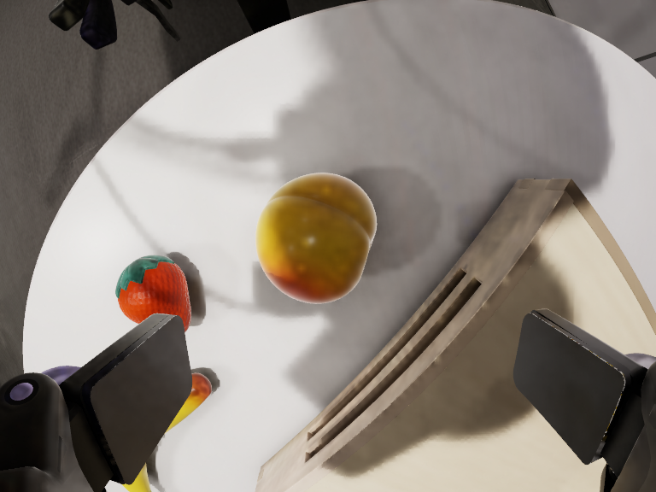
[INFO] TCP line-up move for the round fruit at (319, 229): 1 centimeter to the left, then 2 centimeters up
[INFO] left-right and up-down from the gripper's centerline to the spot at pixel (457, 459): 7 centimeters to the right, then 11 centimeters down
[INFO] end effector tip to the spot at pixel (437, 296) distance: 11 centimeters
[INFO] fingertip centering move for the spot at pixel (377, 243): 2 centimeters to the right, then 1 centimeter up
[INFO] the spot at pixel (377, 243) forward offset from the fingertips along the approach axis: 10 centimeters
